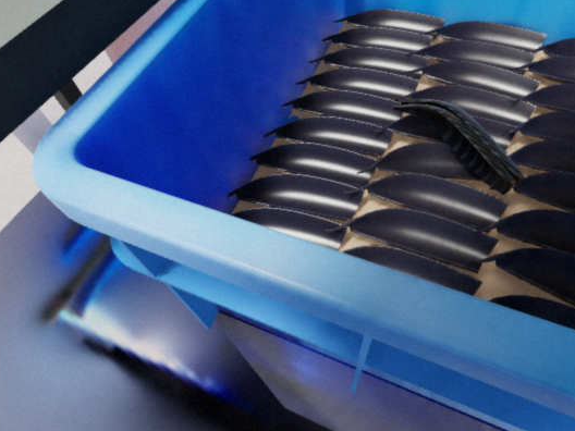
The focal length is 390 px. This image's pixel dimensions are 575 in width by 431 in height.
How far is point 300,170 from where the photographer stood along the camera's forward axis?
1.128ft

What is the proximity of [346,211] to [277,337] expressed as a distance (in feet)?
0.37

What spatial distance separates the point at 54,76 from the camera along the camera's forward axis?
202mm

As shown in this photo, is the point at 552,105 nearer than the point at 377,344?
No

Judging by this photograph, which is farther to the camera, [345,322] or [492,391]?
[492,391]

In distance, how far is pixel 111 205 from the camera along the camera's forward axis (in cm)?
15.1

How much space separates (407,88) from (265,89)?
145mm

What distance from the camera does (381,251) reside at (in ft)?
0.93

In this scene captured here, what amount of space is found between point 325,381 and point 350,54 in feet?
1.08

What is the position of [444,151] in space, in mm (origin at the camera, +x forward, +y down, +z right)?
(330, -54, 133)

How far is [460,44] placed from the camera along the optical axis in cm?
39.8

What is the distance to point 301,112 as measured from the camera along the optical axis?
1.267 ft

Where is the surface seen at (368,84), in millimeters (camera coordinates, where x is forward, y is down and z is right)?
(391, -131, 81)

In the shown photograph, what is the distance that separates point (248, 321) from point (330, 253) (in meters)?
0.19

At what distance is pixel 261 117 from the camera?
1.099ft

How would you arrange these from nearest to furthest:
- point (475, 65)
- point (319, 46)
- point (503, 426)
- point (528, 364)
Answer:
point (528, 364) → point (503, 426) → point (475, 65) → point (319, 46)

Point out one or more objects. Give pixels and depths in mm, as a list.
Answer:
- finished moulding (349, 100): 376 mm

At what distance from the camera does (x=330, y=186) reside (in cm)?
31.9
